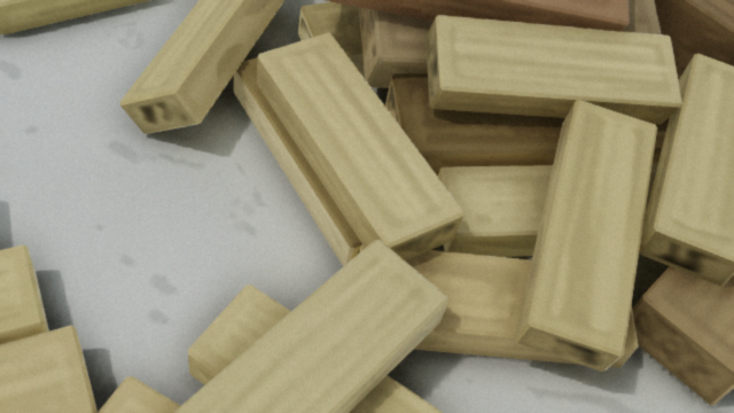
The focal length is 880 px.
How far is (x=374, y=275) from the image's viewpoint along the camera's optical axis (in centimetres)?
14.9

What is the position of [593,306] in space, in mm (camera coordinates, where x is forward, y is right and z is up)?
(151, 39, -17)

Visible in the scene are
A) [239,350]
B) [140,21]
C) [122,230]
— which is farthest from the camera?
[140,21]

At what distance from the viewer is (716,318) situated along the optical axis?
0.520ft

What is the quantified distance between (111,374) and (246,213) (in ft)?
0.14

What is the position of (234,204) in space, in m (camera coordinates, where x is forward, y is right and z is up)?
(0.175, -0.027, 0.000)

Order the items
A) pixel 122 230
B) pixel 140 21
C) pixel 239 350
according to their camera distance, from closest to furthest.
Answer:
pixel 239 350, pixel 122 230, pixel 140 21

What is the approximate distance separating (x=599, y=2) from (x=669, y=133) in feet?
0.10

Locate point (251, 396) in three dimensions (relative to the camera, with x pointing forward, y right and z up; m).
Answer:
(0.133, -0.018, -0.029)

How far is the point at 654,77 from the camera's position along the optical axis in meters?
0.18

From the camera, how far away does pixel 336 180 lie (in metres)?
0.16

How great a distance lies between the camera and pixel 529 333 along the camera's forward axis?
5.90 inches

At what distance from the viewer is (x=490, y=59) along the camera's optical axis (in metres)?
0.17

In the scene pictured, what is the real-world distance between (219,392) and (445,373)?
46 millimetres

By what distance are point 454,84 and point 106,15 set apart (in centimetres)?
8.6

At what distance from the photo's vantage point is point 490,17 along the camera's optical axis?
0.592 feet

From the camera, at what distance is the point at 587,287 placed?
152mm

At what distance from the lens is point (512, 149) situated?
0.18 meters

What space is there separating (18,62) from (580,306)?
0.13m

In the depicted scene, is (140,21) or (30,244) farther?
(140,21)

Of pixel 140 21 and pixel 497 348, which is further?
pixel 140 21

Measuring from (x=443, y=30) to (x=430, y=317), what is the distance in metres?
0.06

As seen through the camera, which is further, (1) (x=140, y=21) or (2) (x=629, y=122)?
(1) (x=140, y=21)
